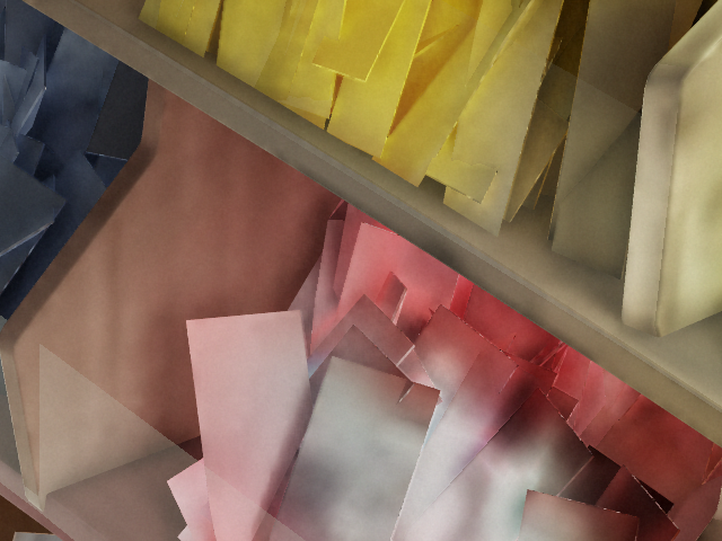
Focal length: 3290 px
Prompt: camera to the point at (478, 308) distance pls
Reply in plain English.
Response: As far as I can tell, the point at (478, 308) is 74.2 centimetres from the camera.

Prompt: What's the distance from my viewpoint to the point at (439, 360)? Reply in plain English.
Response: The point at (439, 360) appears at a camera distance of 73.4 centimetres.

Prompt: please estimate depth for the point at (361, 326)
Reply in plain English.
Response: The camera sees the point at (361, 326) at a depth of 73.8 centimetres.

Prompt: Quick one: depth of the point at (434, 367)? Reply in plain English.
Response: The range from the camera to the point at (434, 367) is 73.4 centimetres.

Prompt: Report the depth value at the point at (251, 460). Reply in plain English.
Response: The image puts the point at (251, 460) at a depth of 72.1 centimetres.

